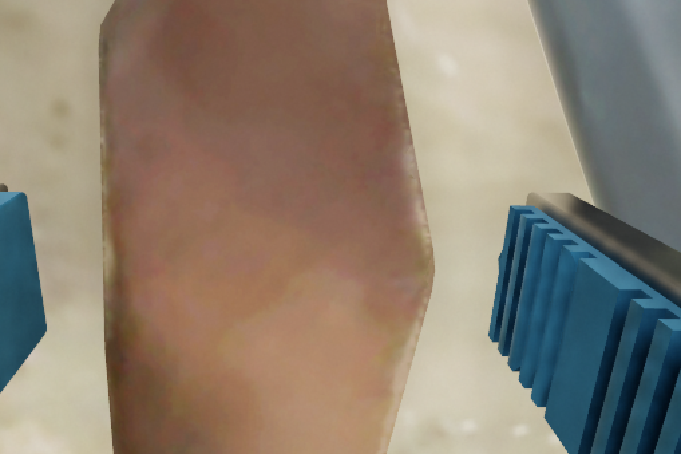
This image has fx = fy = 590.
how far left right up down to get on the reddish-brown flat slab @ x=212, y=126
About 9 millimeters left and 17 millimeters up.
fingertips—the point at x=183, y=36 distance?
About 38 millimeters.
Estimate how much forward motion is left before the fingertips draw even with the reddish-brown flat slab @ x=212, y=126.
Roughly 15 millimeters.
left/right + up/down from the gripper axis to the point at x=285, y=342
You'd move 2 millimeters right and 15 millimeters down.
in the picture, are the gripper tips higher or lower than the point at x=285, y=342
The gripper tips are higher in the picture.
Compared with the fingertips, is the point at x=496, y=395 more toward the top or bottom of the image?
The point at x=496, y=395 is nearer the bottom of the image than the fingertips.
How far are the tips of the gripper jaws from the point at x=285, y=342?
Something like 16 millimeters.
